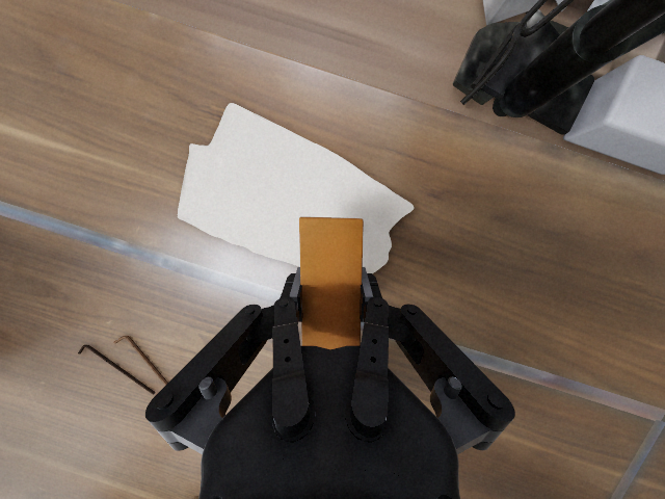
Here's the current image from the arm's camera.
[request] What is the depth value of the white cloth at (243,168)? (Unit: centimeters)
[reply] 23.8 cm
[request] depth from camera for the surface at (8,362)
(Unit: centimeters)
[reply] 28.6 cm
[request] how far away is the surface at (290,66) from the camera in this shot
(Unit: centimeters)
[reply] 22.6 cm
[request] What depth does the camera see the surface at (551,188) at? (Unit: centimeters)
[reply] 22.9 cm
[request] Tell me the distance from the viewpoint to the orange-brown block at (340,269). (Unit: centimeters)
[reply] 13.6 cm
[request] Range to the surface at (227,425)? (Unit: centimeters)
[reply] 7.0 cm
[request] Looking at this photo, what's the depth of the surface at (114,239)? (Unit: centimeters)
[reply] 25.8 cm
